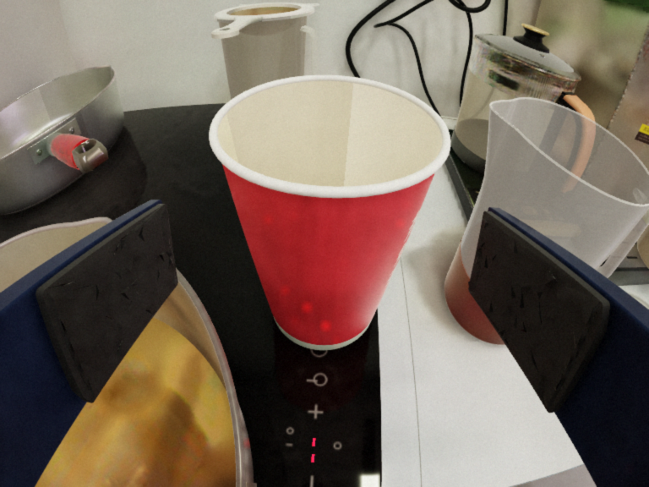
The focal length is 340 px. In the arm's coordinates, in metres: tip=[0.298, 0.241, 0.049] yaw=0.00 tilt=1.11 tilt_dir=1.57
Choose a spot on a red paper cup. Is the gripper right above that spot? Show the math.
Red paper cup: pixel (309, 159)
Spot straight below the gripper: (319, 384)
Offset right in the picture ≈ -0.009 m
Offset up in the picture ≈ 0.092 m
Picture right, in the arm's axes = (cos(yaw), sin(yaw)) = (cos(0.00), sin(0.00)) = (1.000, 0.000)
Picture up, in the arm's axes = (-sin(yaw), cos(yaw)) = (0.000, 1.000)
Move = offset right × picture right + offset up × picture up = -0.009 × (1.000, 0.000) + 0.092 × (0.000, 1.000) = (-0.009, 0.092) m
Goal = tip + move = (0.298, 0.241) + (-0.009, 0.092) = (0.289, 0.333) m
Distance to move = √((-0.009)² + 0.092²) = 0.092 m
Lined up (within 0.02 m)? 0.092 ≥ 0.02, so no
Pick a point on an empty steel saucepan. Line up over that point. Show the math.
Empty steel saucepan: pixel (76, 131)
Spot straight below the gripper: (319, 384)
Offset right in the picture ≈ -0.252 m
Offset up in the picture ≈ 0.195 m
Picture right, in the arm's axes = (cos(yaw), sin(yaw)) = (cos(0.00), sin(0.00)) = (1.000, 0.000)
Picture up, in the arm's axes = (-sin(yaw), cos(yaw)) = (0.000, 1.000)
Move = offset right × picture right + offset up × picture up = -0.252 × (1.000, 0.000) + 0.195 × (0.000, 1.000) = (-0.252, 0.195) m
Goal = tip + move = (0.298, 0.241) + (-0.252, 0.195) = (0.046, 0.436) m
Distance to move = √((-0.252)² + 0.195²) = 0.319 m
Lined up to begin with (within 0.02 m)? 0.319 ≥ 0.02, so no
